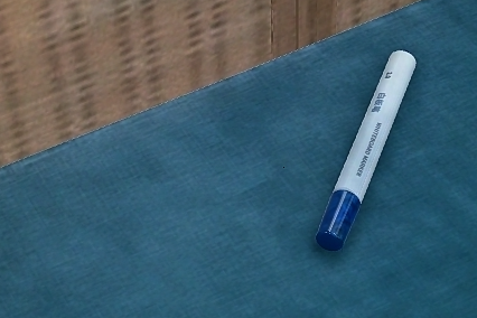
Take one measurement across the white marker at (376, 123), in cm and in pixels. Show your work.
True size ≈ 1.5 cm
Edge pixels: (363, 118), (390, 129)
Size in pixels = √((390 - 363)² + (129 - 118)²) = 29 px
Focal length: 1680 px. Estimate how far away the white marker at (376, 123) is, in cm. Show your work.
Depth = focal length × true size / size in pixels = 1680 × 1.5 / 29 = 86.9 cm
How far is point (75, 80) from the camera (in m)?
1.41
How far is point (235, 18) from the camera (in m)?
1.45
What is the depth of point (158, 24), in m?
1.41
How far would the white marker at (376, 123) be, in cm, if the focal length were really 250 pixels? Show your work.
Depth = focal length × true size / size in pixels = 250 × 1.5 / 29 = 12.9 cm
